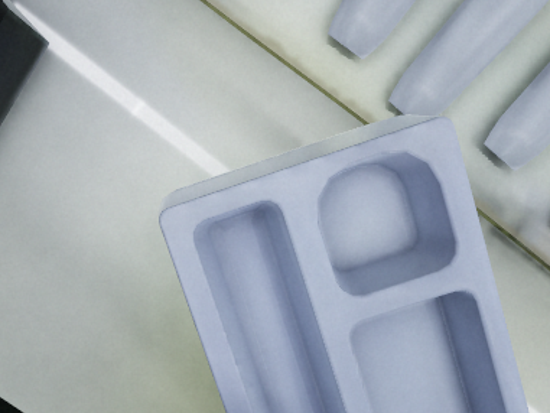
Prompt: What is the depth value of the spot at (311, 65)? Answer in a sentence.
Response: The depth of the spot at (311, 65) is 309 mm.

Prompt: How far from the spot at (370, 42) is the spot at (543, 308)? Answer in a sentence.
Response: Measured point to point, the spot at (543, 308) and the spot at (370, 42) are 234 mm apart.

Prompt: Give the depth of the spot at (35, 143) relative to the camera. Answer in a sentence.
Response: From the look of it, the spot at (35, 143) is 294 mm from the camera.

